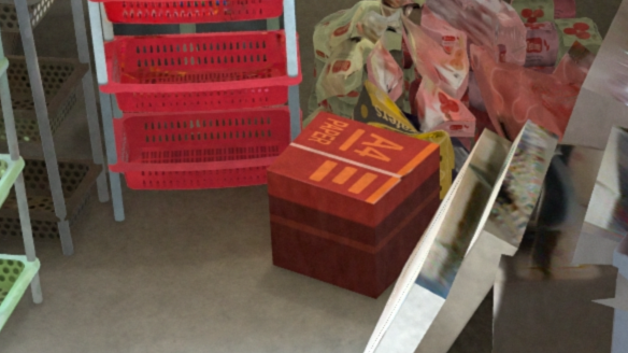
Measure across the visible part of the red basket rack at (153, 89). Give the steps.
Real size: about 48.6 cm
Opposite edges: (99, 92), (301, 73)
Size in the image = sqrt((301 - 99)^2 + (92 - 73)^2) = 203 px
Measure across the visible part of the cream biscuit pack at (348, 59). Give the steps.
Real size: about 17.1 cm
Opposite edges: (333, 95), (359, 36)
Size in the image = sqrt((359 - 333)^2 + (95 - 36)^2) = 64 px
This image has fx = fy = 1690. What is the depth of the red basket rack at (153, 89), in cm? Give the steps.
Distance = focal length * real size / size in the image = 1690 * 48.6 / 203 = 404.6 cm
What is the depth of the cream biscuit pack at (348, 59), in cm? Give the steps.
Distance = focal length * real size / size in the image = 1690 * 17.1 / 64 = 451.5 cm
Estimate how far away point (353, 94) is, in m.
4.517
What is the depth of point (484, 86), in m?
4.499
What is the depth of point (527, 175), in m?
3.584
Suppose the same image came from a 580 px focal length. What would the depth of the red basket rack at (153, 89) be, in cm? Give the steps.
Distance = focal length * real size / size in the image = 580 * 48.6 / 203 = 138.9 cm
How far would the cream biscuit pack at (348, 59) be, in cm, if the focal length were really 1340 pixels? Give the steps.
Distance = focal length * real size / size in the image = 1340 * 17.1 / 64 = 358.0 cm
